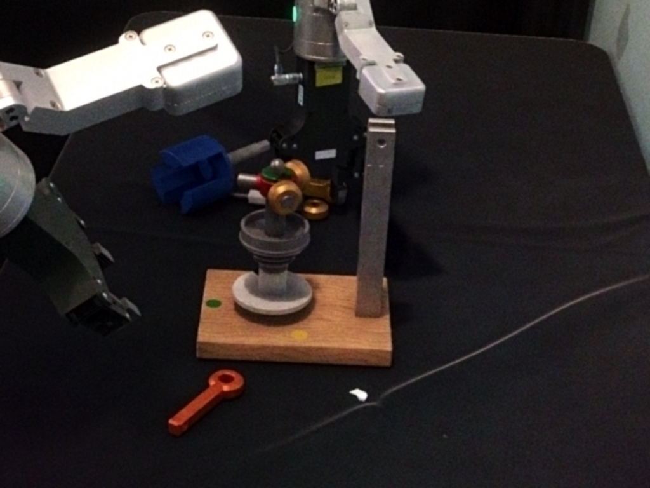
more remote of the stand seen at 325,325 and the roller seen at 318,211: The roller.
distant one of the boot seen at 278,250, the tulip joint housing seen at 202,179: The tulip joint housing.
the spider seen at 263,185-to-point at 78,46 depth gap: 95 centimeters.
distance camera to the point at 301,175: 108 centimeters.
